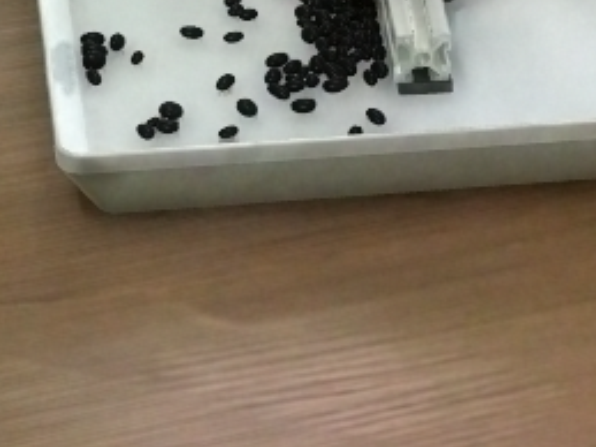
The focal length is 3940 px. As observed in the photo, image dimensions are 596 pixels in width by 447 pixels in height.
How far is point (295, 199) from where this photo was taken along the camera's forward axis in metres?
1.33

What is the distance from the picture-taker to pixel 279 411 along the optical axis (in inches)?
49.15

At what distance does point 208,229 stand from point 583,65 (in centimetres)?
16.0

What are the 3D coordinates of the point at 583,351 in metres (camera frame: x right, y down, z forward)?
(0.092, 0.041, 1.272)

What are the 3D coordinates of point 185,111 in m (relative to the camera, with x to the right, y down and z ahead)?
(-0.039, -0.039, 1.372)

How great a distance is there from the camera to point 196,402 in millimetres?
1252

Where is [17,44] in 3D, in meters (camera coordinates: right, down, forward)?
(-0.100, -0.064, 1.409)

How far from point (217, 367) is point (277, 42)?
0.589ft

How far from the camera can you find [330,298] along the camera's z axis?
1.29 meters

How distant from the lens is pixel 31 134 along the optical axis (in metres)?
1.37

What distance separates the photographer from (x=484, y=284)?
130.0 centimetres

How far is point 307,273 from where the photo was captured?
1305 mm

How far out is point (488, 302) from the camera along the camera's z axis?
1292 mm

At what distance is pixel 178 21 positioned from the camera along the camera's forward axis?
1.42 metres

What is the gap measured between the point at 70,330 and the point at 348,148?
11.2 cm

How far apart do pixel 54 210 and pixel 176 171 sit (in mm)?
50
